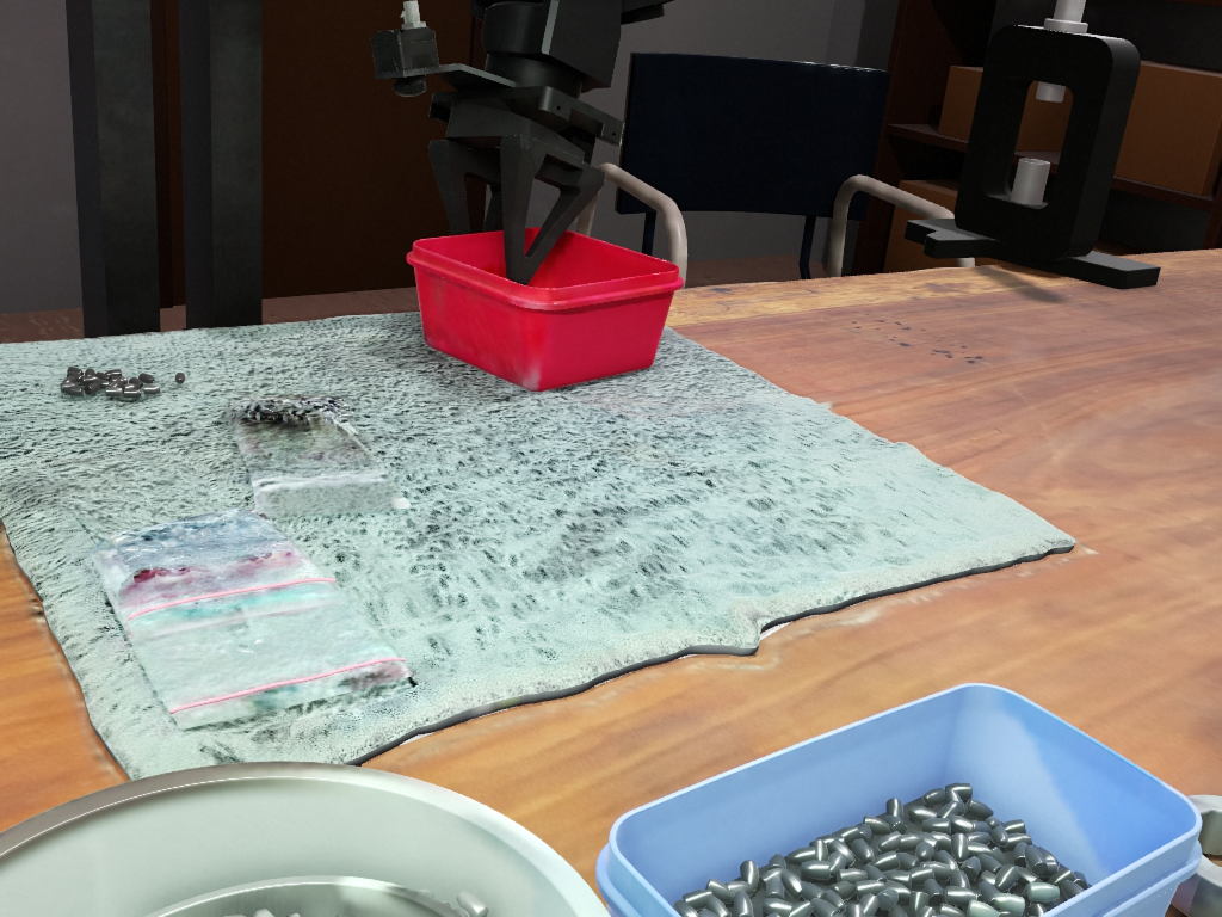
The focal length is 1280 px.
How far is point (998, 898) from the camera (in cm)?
30.8
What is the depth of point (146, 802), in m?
0.285
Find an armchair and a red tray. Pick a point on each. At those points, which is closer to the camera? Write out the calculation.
Armchair: at (682, 127), depth ≈ 206.5 cm
Red tray: at (593, 281), depth ≈ 74.6 cm
Compare the depths: 74.6 < 206.5
Closer: red tray
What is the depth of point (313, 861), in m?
0.299
